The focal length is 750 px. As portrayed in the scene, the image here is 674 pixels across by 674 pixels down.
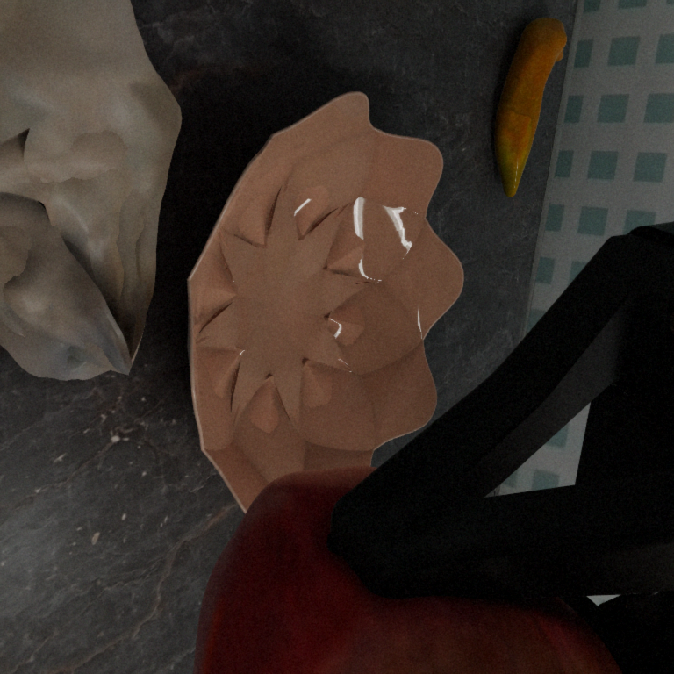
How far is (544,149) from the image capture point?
0.780 m

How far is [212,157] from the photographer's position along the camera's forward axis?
41.8 centimetres

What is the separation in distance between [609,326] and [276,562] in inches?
2.38

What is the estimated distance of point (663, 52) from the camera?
774 mm

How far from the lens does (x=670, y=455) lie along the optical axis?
0.131 meters

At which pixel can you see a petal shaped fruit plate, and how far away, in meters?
[303,311], 0.494 meters

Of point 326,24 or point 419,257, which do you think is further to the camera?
point 419,257

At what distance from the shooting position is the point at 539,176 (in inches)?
30.80

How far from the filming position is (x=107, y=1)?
0.299 metres

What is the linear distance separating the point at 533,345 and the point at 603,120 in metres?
0.786

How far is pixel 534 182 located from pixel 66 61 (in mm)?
580

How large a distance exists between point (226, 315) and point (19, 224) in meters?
0.136

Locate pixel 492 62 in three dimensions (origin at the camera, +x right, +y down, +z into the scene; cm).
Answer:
(13.7, -24.1, 65.5)

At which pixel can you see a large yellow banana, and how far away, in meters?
[522, 101], 0.655 meters

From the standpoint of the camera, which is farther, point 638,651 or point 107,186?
point 107,186

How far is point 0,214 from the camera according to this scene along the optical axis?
0.316m

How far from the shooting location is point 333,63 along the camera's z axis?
0.485 metres

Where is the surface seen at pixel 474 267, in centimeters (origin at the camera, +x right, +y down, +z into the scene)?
(12.9, -6.5, 69.9)

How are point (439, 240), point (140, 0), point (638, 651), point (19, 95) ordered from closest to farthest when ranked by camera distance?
point (638, 651), point (19, 95), point (140, 0), point (439, 240)
